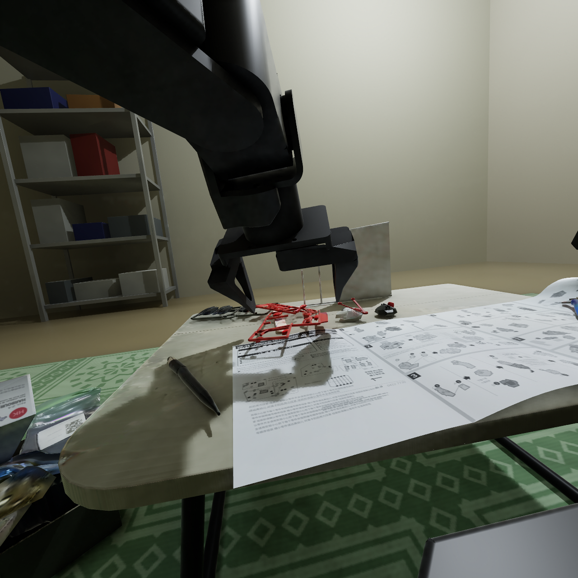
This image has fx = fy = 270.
Can you tell how far the black hobby knife at [190, 382] is from the camera? Answer in m. Leave out the unit.
0.194

What's the depth of the instruction manual at [374, 363] in this frame? Answer in m. Leave out the unit.
0.217

At what distance from the camera does the dark grey parts runner at [243, 309] appear? Answer in m. Leave out the unit.
0.419

